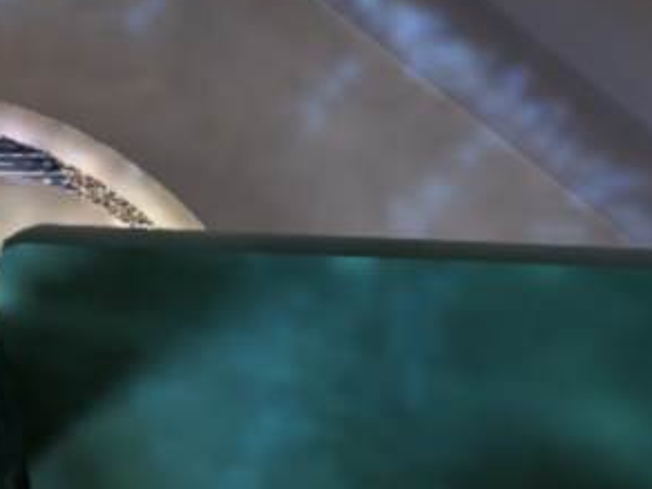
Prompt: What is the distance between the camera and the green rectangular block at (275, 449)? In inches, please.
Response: Approximately 3.3 in

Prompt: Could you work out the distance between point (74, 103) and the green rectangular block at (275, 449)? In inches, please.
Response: Approximately 10.8 in

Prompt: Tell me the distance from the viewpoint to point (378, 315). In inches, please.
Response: Approximately 3.2 in

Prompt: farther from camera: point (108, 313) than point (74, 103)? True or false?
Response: False

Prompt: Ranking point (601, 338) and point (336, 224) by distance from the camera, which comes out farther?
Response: Point (336, 224)

